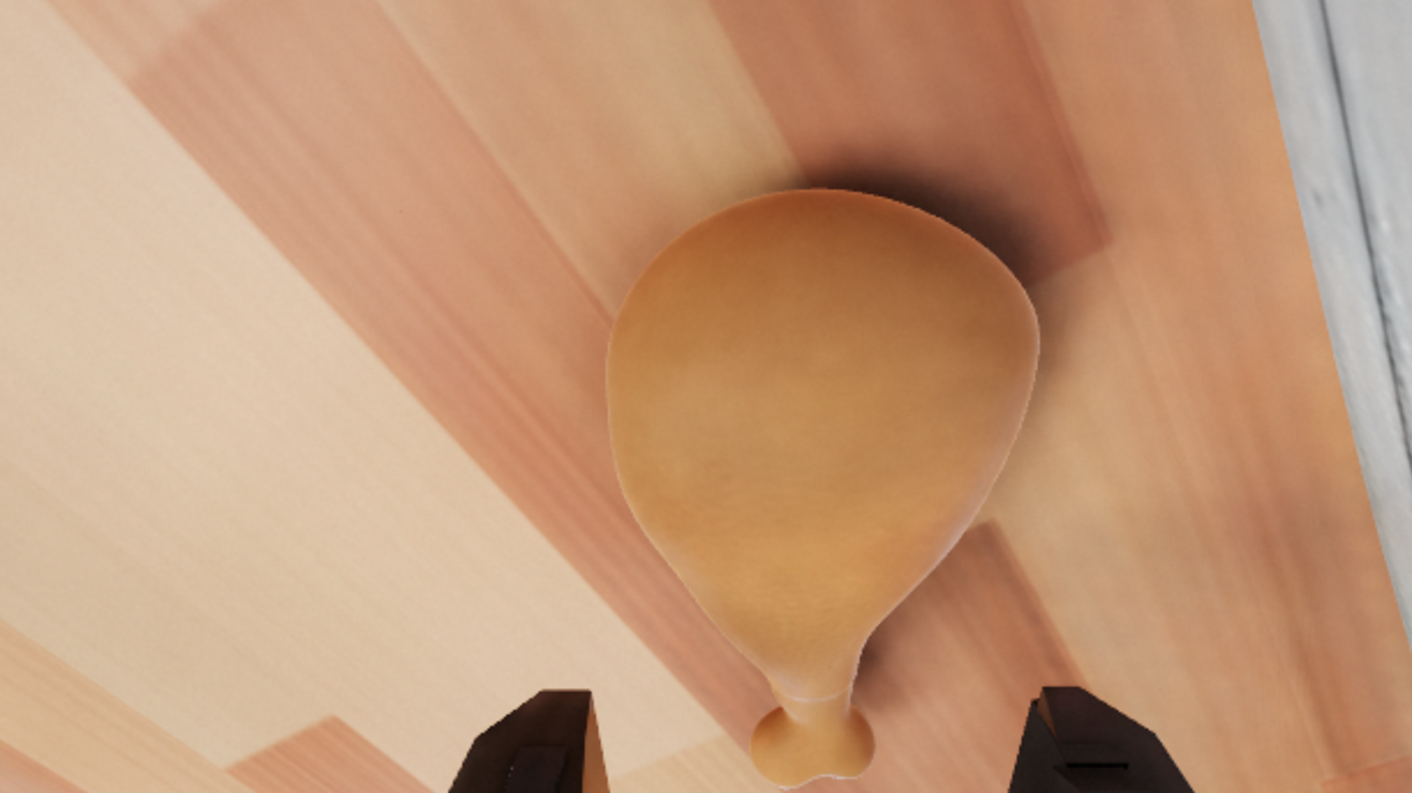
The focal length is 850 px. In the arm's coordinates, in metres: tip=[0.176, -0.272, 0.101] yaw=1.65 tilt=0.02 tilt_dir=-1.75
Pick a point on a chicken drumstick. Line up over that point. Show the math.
Chicken drumstick: at (775, 428)
Going straight down, the gripper lands at: (812, 667)
Gap right in the picture ≈ -0.005 m
Gap up in the picture ≈ 0.041 m
Picture right, in the arm's axes = (cos(yaw), sin(yaw)) = (cos(1.65), sin(1.65)) = (-0.079, 0.997)
Picture up, in the arm's axes = (-sin(yaw), cos(yaw)) = (-0.997, -0.079)
Move = gap right × picture right + gap up × picture up = -0.005 × (-0.079, 0.997) + 0.041 × (-0.997, -0.079) = (-0.040, -0.008) m
New position = tip + move = (0.176, -0.272) + (-0.040, -0.008) = (0.136, -0.280) m
Distance to move = √((-0.040)² + (-0.008)²) = 0.041 m
Lined up already (within 0.02 m)? 0.041 ≥ 0.02, so no
